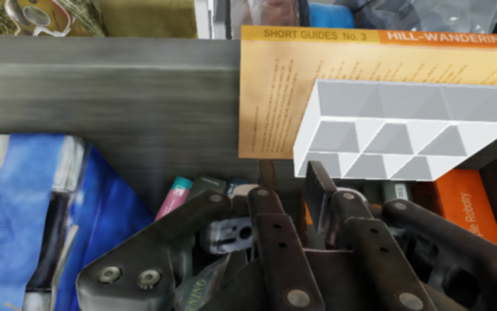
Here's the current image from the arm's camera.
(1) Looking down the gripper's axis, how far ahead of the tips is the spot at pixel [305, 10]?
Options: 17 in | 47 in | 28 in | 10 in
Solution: 10 in
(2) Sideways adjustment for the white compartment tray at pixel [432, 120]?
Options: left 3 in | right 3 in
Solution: right 3 in
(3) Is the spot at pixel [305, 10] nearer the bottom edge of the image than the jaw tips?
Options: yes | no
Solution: no
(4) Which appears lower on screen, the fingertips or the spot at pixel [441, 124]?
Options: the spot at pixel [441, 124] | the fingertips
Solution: the fingertips
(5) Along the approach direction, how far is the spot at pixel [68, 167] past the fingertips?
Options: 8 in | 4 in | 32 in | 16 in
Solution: 4 in
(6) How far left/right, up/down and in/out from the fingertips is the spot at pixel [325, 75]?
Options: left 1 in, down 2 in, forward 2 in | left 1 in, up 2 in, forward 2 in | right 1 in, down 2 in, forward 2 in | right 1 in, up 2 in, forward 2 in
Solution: right 1 in, up 2 in, forward 2 in
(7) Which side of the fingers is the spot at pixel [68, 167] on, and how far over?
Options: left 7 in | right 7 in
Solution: left 7 in
